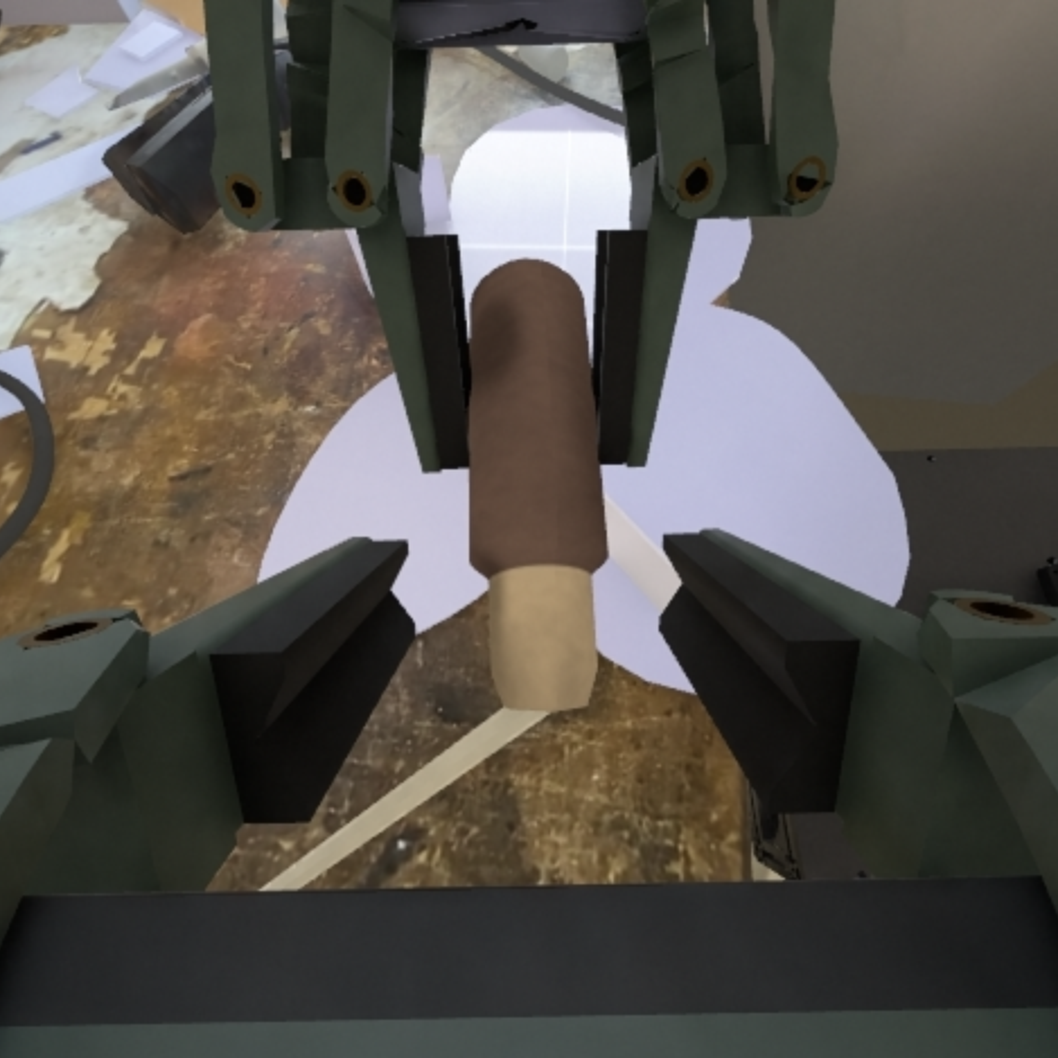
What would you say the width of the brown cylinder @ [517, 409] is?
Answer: I'd put it at 3.2 centimetres.
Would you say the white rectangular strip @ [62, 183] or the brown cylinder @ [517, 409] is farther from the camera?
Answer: Farther: the white rectangular strip
